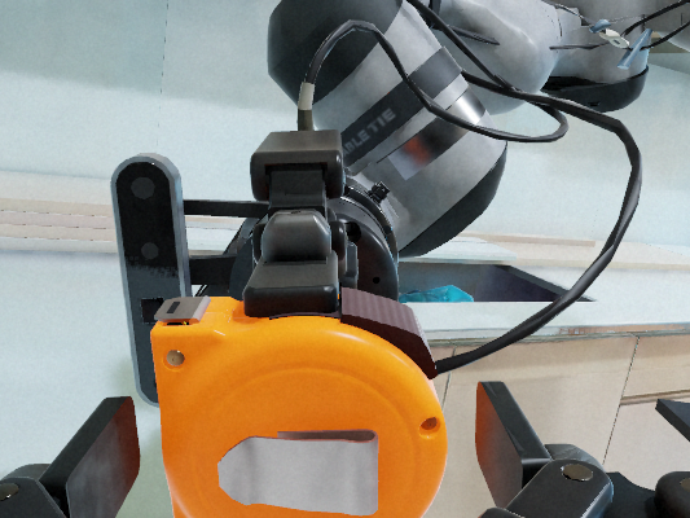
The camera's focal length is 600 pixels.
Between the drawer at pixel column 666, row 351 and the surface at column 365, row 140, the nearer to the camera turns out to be the surface at column 365, row 140.
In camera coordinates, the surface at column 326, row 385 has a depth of 13.1 cm.
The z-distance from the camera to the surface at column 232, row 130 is 118.4 cm.
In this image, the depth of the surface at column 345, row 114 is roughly 36.2 cm.
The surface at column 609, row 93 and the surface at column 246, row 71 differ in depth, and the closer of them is the surface at column 609, row 93.
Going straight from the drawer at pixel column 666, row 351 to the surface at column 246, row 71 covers 95.4 cm.
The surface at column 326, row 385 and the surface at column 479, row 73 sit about 46.2 cm from each other.
